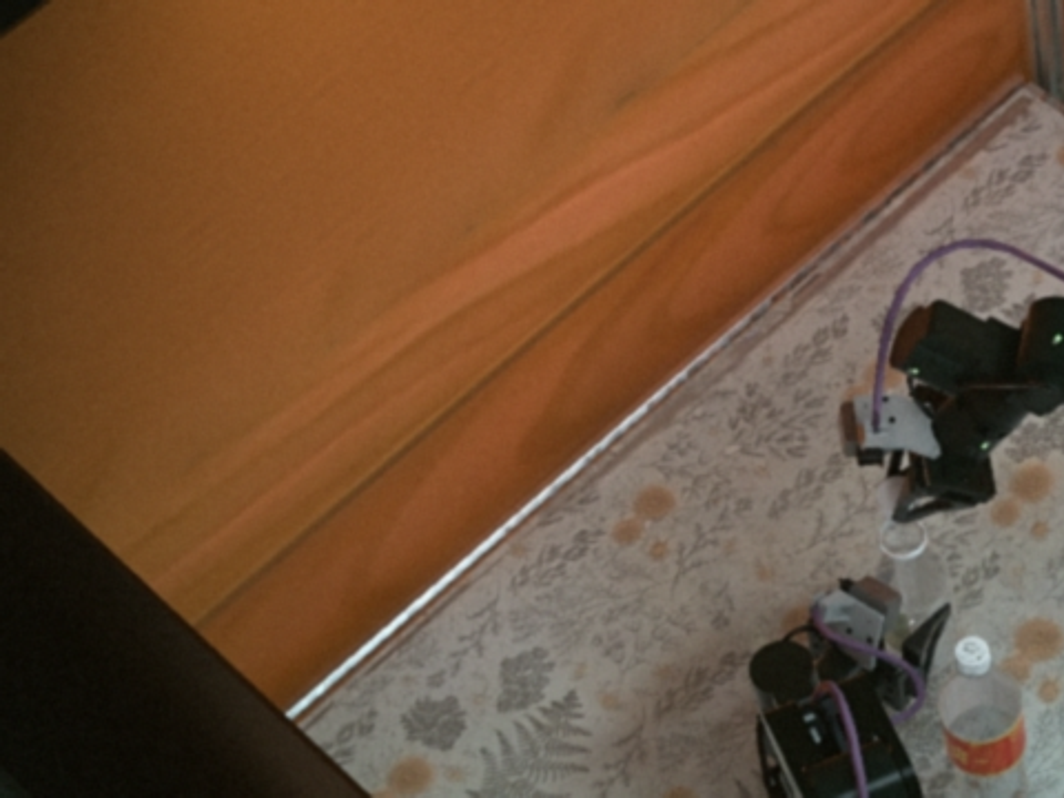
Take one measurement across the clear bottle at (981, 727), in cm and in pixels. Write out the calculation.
True span: about 6.9 cm
Edges: (942, 732), (1023, 722)
Apparent span = sqrt((1023 - 942)^2 + (732 - 722)^2) = 82 px
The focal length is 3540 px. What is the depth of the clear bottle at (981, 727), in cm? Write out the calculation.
Distance from the camera = focal length * true span / apparent span = 3540 * 6.9 / 82 = 297.9 cm
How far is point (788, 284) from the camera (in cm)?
351.9
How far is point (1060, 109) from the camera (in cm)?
358.9
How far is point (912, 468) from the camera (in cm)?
296.0
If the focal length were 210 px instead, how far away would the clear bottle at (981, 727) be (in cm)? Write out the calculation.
Distance from the camera = focal length * true span / apparent span = 210 * 6.9 / 82 = 17.7 cm
